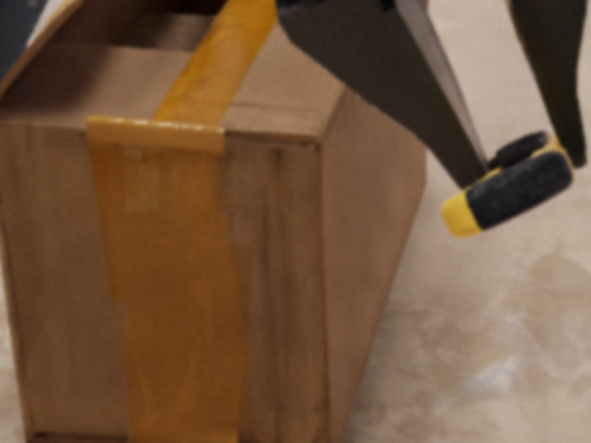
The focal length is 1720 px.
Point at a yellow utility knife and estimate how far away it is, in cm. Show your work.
Pixel: (535, 179)
Edge pixels: (441, 215), (566, 153)
Apparent span = sqrt((566 - 441)**2 + (215 - 153)**2) = 140 px
Physical span ~ 3.3 cm
Depth = focal length * physical span / apparent span = 1720 * 3.3 / 140 = 40.5 cm
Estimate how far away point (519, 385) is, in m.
0.650
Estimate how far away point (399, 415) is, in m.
0.633
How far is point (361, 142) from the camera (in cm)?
60.0
